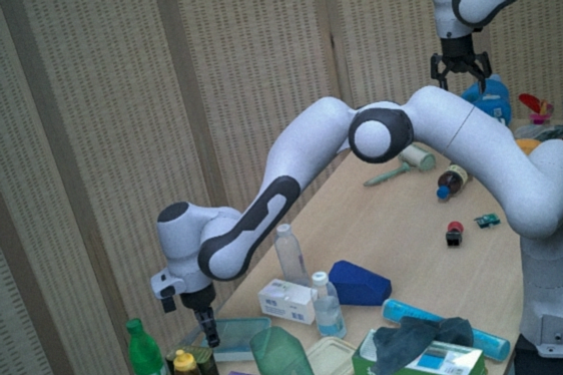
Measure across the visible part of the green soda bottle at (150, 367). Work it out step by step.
Physical size ~ 6.1 cm
Opposite edges: (134, 373), (164, 363)
Size in the image = sqrt((164 - 134)**2 + (373 - 363)**2) = 32 px
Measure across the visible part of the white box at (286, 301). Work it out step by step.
Physical size ~ 8.1 cm
Opposite edges: (283, 317), (292, 282)
Size in the image = sqrt((292 - 283)**2 + (317 - 282)**2) = 36 px
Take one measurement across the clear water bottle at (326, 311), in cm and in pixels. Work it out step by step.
Physical size ~ 5.6 cm
Opposite edges: (314, 314), (340, 308)
Size in the image = sqrt((340 - 314)**2 + (314 - 308)**2) = 27 px
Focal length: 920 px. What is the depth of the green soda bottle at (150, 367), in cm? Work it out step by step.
Depth = focal length * physical size / size in the image = 920 * 6.1 / 32 = 175.4 cm
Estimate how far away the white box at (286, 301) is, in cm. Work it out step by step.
Depth = focal length * physical size / size in the image = 920 * 8.1 / 36 = 207.0 cm
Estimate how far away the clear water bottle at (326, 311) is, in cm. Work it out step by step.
Depth = focal length * physical size / size in the image = 920 * 5.6 / 27 = 190.8 cm
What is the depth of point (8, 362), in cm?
161.3
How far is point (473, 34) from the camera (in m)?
2.990
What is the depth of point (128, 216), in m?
2.976
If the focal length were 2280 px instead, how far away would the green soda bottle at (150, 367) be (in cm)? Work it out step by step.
Depth = focal length * physical size / size in the image = 2280 * 6.1 / 32 = 434.6 cm
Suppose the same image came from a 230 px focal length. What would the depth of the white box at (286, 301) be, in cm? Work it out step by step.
Depth = focal length * physical size / size in the image = 230 * 8.1 / 36 = 51.8 cm
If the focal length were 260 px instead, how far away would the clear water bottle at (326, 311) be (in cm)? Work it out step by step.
Depth = focal length * physical size / size in the image = 260 * 5.6 / 27 = 53.9 cm
